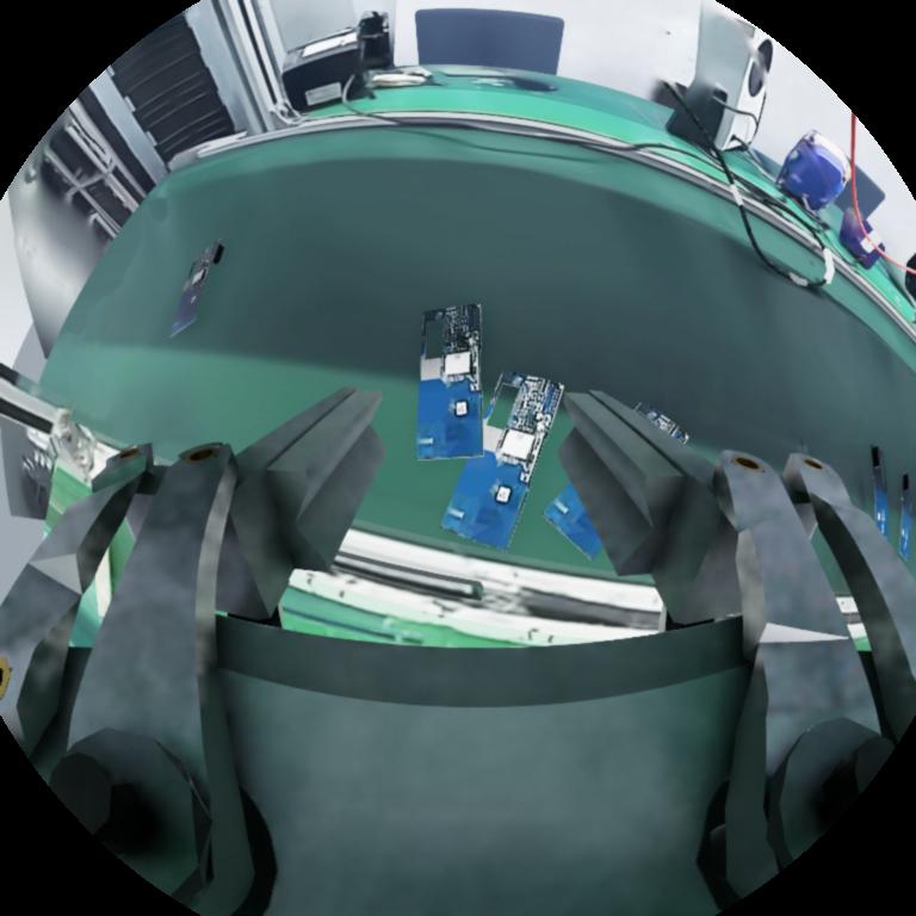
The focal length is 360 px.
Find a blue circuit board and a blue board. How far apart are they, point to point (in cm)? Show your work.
Blue circuit board: pixel (451, 413), depth: about 19.6 cm
Blue board: pixel (183, 319), depth: about 22.2 cm
Gap across the image: about 24.0 cm
Depth gap = 22.2 - 19.6 = 2.6 cm
Straight-line distance = sqrt(gap across the image^2 + depth gap^2) = sqrt(24.0^2 + 2.6^2) = 24.1 cm
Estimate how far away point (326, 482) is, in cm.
7.3
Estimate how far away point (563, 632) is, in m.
0.170
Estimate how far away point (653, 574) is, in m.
0.060
